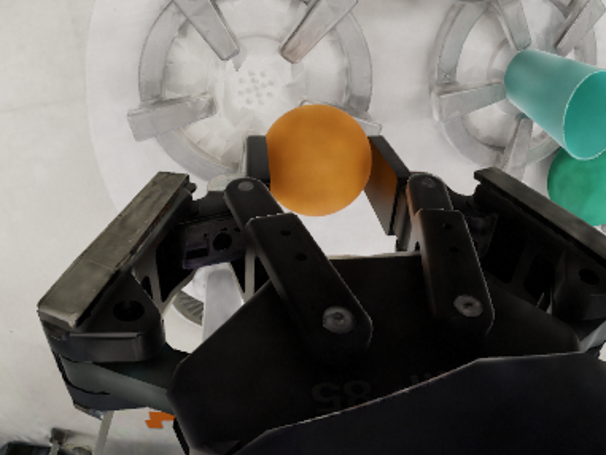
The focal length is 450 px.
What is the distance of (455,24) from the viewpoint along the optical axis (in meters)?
0.228

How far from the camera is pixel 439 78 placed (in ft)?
0.805

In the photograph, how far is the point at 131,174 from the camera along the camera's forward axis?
10.42 inches

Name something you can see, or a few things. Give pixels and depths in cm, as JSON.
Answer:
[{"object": "orange ball", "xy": [323, 169], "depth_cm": 15.0}, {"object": "teal cup", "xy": [590, 129], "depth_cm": 22.0}]

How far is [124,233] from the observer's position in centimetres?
9.4

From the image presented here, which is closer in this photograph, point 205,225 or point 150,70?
point 205,225

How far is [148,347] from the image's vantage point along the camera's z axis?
79 millimetres

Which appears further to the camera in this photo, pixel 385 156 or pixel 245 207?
pixel 385 156

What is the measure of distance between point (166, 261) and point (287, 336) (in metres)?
0.056

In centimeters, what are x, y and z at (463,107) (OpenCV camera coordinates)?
(9.4, -6.4, 24.2)

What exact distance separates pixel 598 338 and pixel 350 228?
21.7 cm

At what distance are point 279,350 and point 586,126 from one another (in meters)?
0.233

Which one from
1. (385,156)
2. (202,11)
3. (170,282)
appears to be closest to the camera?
(170,282)

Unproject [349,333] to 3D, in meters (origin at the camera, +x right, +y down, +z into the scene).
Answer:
(0.008, 0.018, 0.076)

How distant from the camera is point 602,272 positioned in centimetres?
9.5

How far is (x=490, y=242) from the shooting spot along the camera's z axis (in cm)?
14.0

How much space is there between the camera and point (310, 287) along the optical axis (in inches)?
3.36

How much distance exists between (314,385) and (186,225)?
61 millimetres
